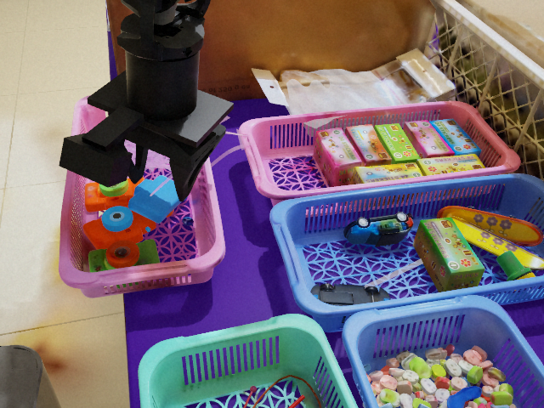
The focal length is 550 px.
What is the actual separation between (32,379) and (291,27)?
591 millimetres

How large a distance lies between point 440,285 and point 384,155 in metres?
0.159

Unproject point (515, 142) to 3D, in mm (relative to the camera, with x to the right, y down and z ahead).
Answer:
(266, -67, 597)

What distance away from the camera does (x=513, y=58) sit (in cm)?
54.8

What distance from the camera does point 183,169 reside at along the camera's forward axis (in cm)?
45.2

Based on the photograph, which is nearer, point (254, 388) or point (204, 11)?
point (254, 388)

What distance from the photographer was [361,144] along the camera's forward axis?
0.587m

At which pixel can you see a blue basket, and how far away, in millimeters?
(483,331), 428 millimeters

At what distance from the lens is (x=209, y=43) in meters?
0.644

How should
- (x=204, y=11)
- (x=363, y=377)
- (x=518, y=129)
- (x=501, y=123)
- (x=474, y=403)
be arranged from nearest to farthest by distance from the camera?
(x=363, y=377)
(x=474, y=403)
(x=204, y=11)
(x=518, y=129)
(x=501, y=123)

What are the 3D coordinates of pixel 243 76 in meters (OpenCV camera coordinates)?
(-0.036, -0.160, 0.684)

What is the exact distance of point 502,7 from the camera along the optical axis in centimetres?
62.4

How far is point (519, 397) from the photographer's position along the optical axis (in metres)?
0.399

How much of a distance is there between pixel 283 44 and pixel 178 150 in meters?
0.284

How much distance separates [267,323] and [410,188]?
209 millimetres

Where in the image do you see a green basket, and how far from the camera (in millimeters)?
(161, 363), 373 millimeters

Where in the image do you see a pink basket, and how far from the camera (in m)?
[150,276], 0.429 m

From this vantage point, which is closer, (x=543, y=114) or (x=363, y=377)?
(x=363, y=377)

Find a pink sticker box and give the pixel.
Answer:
(339, 154)

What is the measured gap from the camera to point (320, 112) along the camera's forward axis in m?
0.611

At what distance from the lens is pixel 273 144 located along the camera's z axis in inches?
24.22
